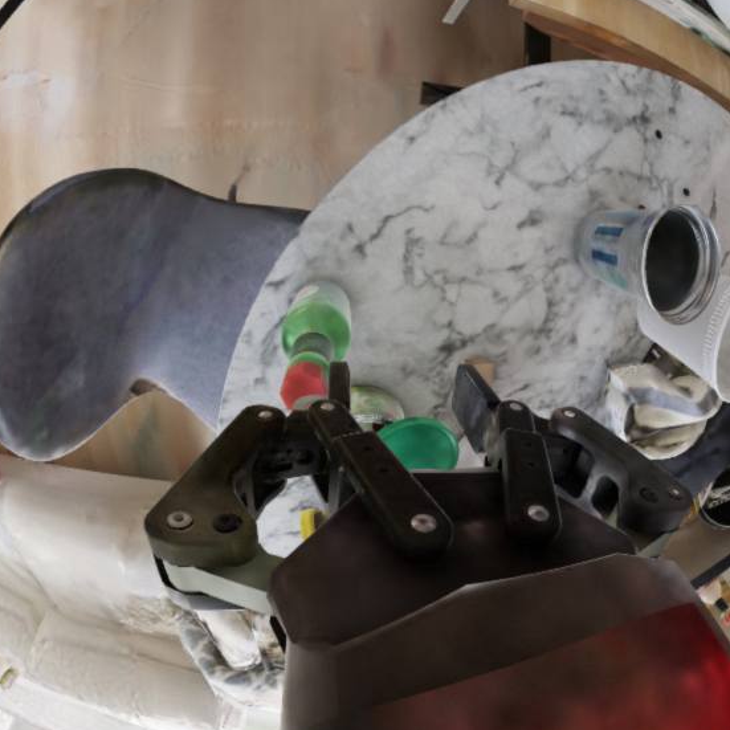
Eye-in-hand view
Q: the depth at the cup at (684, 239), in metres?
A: 0.266 metres
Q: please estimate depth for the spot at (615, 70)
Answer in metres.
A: 0.282 metres
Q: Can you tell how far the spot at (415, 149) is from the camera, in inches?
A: 12.3 inches
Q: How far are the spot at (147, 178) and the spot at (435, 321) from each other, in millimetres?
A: 376 millimetres
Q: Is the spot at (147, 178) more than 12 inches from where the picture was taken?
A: yes
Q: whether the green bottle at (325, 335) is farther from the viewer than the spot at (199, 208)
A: no
